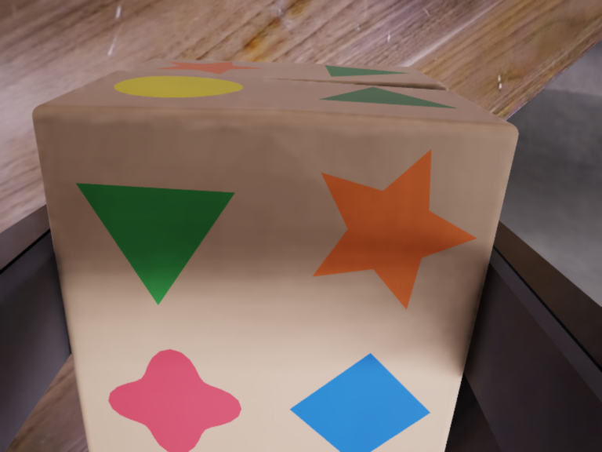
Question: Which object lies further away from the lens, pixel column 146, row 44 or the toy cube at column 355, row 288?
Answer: pixel column 146, row 44

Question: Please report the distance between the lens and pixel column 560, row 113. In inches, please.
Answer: 41.1

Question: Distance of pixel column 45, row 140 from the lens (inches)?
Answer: 2.0

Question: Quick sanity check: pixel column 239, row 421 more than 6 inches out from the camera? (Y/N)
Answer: N

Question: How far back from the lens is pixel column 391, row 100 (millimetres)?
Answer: 61

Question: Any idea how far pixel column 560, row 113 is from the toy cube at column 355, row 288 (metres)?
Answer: 1.143

